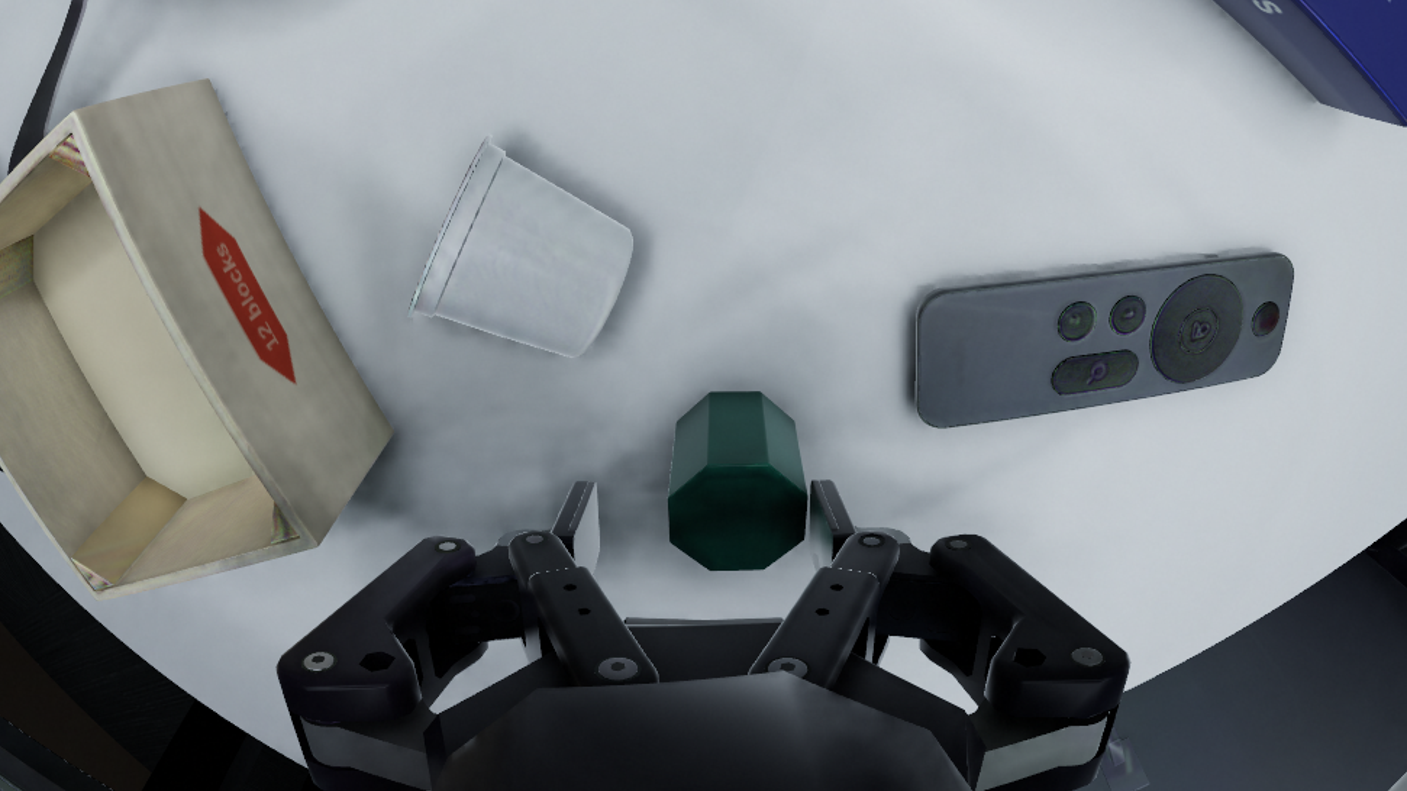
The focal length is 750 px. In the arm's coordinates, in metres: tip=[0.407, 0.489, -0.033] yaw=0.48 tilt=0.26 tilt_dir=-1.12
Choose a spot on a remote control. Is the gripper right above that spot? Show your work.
Remote control: pixel (1204, 302)
Spot straight below the gripper: (706, 448)
Error right in the picture: about 0.158 m
Error up in the picture: about 0.054 m
Picture right, in the arm's axes = (cos(yaw), sin(yaw)) = (cos(0.48), sin(0.48)) = (0.887, 0.462)
Picture up, in the arm's axes = (-sin(yaw), cos(yaw)) = (-0.462, 0.887)
Move = error right * picture right + error up * picture up = 0.158 * (0.887, 0.462) + 0.054 * (-0.462, 0.887) = (0.115, 0.121) m
New position = tip + move = (0.407, 0.489) + (0.115, 0.121) = (0.522, 0.610) m
Distance to move = sqrt(0.115^2 + 0.121^2) = 0.167 m
Lined up (within 0.02 m)? 0.167 >= 0.02, so no
